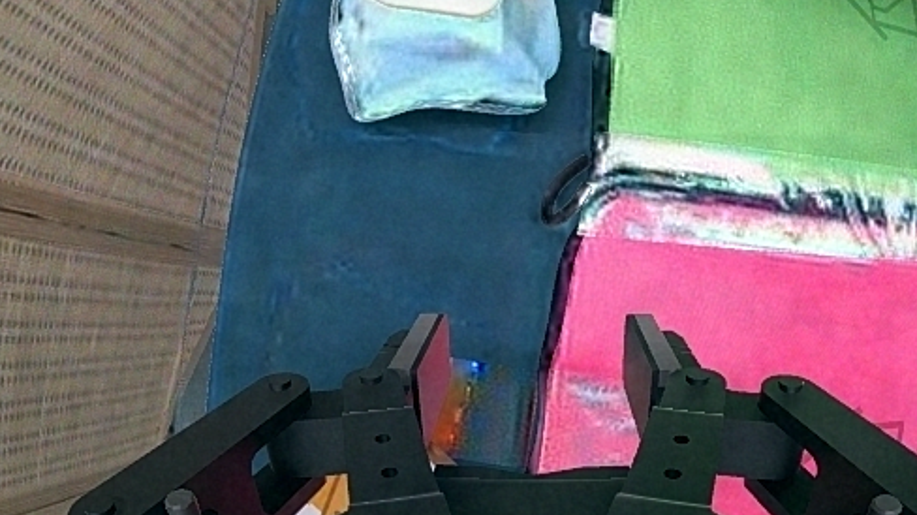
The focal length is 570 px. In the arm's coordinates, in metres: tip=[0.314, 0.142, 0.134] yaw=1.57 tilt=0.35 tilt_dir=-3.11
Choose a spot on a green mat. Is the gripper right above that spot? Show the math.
Green mat: pixel (799, 47)
Where the gripper would land: (541, 328)
Error right in the image ≈ 0.156 m
Error up in the image ≈ 0.160 m
Image right, in the arm's axes = (cos(yaw), sin(yaw)) = (cos(1.57), sin(1.57)) = (0.001, 1.000)
Image up, in the arm's axes = (-sin(yaw), cos(yaw)) = (-1.000, 0.001)
Move = error right × image right + error up × image up = 0.156 × (0.001, 1.000) + 0.160 × (-1.000, 0.001) = (-0.160, 0.156) m
Goal = tip + move = (0.314, 0.142) + (-0.160, 0.156) = (0.154, 0.298) m
Length of the move = √((-0.160)² + 0.156²) = 0.223 m
Lined up (within 0.02 m)? 0.223 ≥ 0.02, so no
